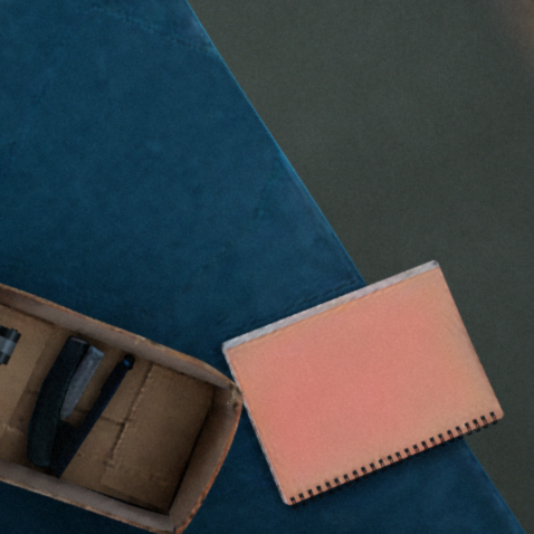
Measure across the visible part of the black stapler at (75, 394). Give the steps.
Physical size ≈ 10.8 cm
Edge pixels: (35, 466), (101, 350)
Size in the image = √((101 - 35)² + (466 - 350)²) = 133 px
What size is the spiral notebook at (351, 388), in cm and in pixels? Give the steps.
Physical size ≈ 20.4 cm
Edge pixels: (253, 428), (470, 340)
Size in the image = √((470 - 253)² + (428 - 340)²) = 234 px
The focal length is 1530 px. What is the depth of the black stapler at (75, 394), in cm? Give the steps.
Depth = focal length · physical size / size in the image = 1530 · 10.8 / 133 = 124.2 cm
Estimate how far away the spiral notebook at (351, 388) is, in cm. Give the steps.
Depth = focal length · physical size / size in the image = 1530 · 20.4 / 234 = 133.4 cm
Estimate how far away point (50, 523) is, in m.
1.272
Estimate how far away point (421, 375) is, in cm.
132.1
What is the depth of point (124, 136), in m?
1.325
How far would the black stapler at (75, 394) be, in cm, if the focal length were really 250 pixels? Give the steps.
Depth = focal length · physical size / size in the image = 250 · 10.8 / 133 = 20.3 cm
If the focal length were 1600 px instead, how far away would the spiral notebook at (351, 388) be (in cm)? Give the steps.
Depth = focal length · physical size / size in the image = 1600 · 20.4 / 234 = 139.5 cm
